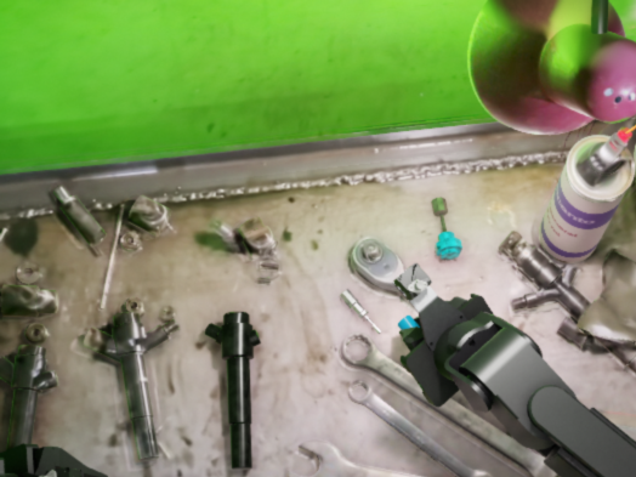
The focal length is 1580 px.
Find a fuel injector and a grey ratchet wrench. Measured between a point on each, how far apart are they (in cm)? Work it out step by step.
Fuel injector: at (132, 365), depth ≈ 160.4 cm
Grey ratchet wrench: at (373, 267), depth ≈ 166.1 cm
Offset in the image plane ≈ 26.1 cm
Depth offset = 166.1 − 160.4 = 5.7 cm
Total distance = √(offset in the image plane² + depth offset²) = √(26.1² + 5.7²) = 26.7 cm
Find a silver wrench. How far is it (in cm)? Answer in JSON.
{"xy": [452, 409], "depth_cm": 164.2}
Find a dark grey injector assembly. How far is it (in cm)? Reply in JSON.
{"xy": [529, 257], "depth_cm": 166.6}
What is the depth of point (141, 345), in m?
1.610
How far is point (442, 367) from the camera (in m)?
1.523
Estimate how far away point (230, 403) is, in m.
1.609
